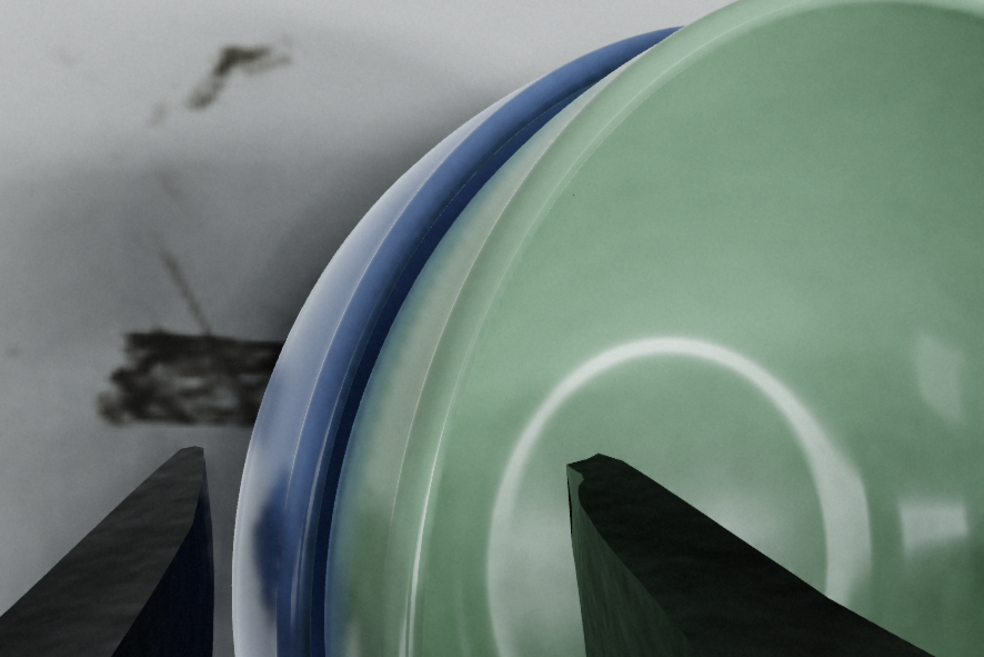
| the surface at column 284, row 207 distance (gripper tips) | 6.4 cm |
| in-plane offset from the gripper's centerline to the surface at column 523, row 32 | right 2.6 cm; up 2.8 cm |
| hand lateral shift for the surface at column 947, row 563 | right 8.5 cm |
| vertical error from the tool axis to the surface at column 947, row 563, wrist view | down 4.0 cm |
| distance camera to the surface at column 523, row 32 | 20.2 cm |
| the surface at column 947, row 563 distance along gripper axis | 3.7 cm |
